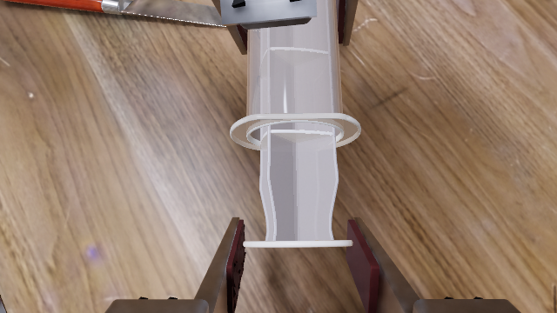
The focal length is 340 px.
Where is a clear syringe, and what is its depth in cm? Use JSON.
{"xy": [299, 156], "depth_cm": 16.2}
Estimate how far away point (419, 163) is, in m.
0.225
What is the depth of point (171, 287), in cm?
20.5
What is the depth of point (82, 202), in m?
0.218
